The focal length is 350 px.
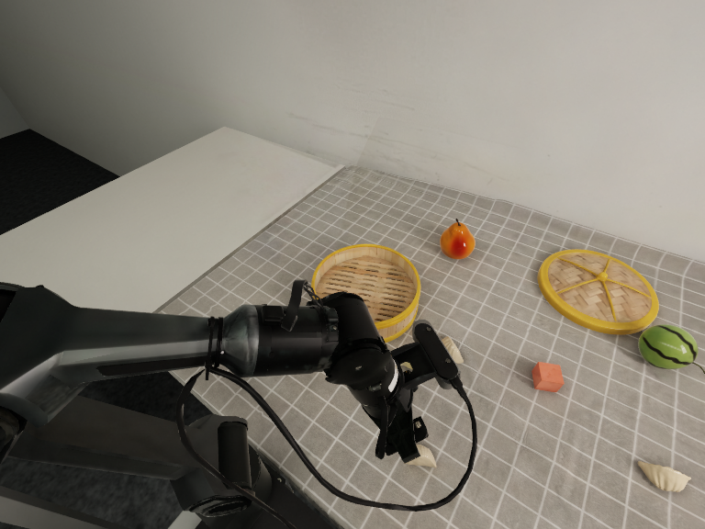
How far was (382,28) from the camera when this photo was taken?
32.98 inches

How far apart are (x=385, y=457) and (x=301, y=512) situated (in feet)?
0.456

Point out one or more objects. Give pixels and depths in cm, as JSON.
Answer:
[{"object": "green watermelon", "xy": [669, 348], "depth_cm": 57.5}, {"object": "orange red pear", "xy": [462, 241], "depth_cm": 77.7}, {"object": "yellow rimmed bamboo steamer lid", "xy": [614, 306], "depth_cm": 68.0}, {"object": "orange cube block", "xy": [548, 374], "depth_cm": 57.9}]

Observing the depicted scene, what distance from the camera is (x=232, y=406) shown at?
59.4cm

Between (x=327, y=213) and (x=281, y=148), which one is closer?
(x=327, y=213)

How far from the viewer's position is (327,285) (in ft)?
2.440

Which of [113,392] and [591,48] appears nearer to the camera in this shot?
[591,48]

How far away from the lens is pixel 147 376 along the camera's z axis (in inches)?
57.37

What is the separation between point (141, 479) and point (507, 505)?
4.056 ft

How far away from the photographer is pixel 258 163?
1183mm

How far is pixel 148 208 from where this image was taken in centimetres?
102.4

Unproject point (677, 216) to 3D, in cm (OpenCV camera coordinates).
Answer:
(67.3, -10.0, 72.0)

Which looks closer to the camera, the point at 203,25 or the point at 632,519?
the point at 632,519

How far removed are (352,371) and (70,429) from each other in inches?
8.95

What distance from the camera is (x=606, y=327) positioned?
66.0 centimetres

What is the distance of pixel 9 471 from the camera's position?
121.9 cm

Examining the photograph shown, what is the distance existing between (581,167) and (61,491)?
5.979 ft

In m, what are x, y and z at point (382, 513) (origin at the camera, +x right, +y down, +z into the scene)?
(0.041, 0.345, 0.482)
